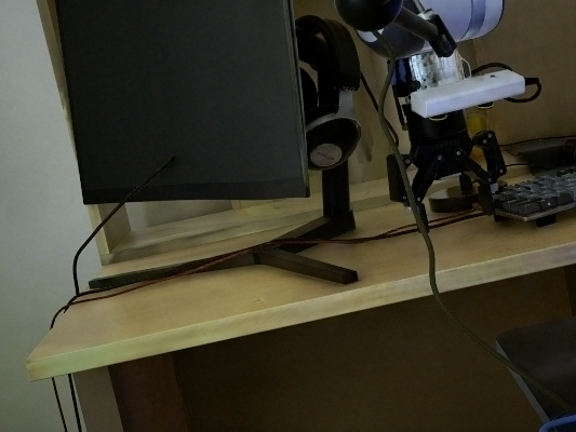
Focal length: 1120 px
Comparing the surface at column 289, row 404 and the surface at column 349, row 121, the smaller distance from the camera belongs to the surface at column 349, row 121.
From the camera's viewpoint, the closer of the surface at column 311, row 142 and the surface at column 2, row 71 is the surface at column 311, row 142.
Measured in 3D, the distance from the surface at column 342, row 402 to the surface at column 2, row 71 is 0.87 meters.
